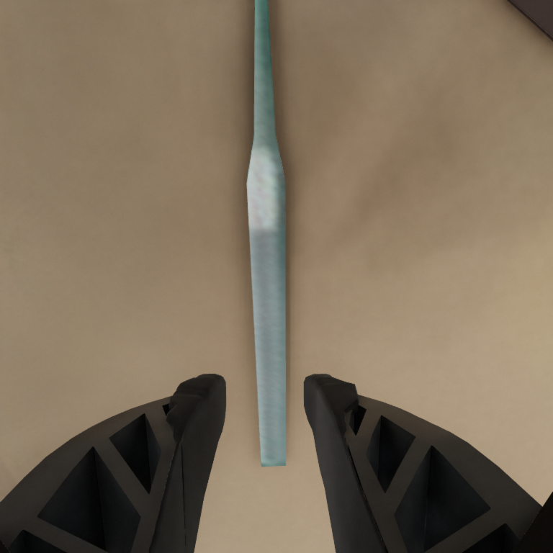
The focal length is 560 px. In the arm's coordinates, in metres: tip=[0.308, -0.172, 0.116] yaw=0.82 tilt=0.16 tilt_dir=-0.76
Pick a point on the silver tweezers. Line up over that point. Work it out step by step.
Silver tweezers: at (268, 299)
Going straight down, the gripper lands at: (254, 318)
Gap right in the picture ≈ 0.004 m
Gap up in the picture ≈ 0.006 m
Picture right, in the arm's axes = (cos(yaw), sin(yaw)) = (cos(0.82), sin(0.82)) = (0.682, 0.731)
Picture up, in the arm's axes = (-sin(yaw), cos(yaw)) = (-0.731, 0.682)
Move = gap right · picture right + gap up · picture up = 0.004 · (0.682, 0.731) + 0.006 · (-0.731, 0.682) = (-0.002, 0.007) m
Target = tip + move = (0.308, -0.172) + (-0.002, 0.007) = (0.306, -0.165) m
Distance to move = √((-0.002)² + 0.007²) = 0.007 m
Lined up already (within 0.02 m)? 0.007 < 0.02, so yes
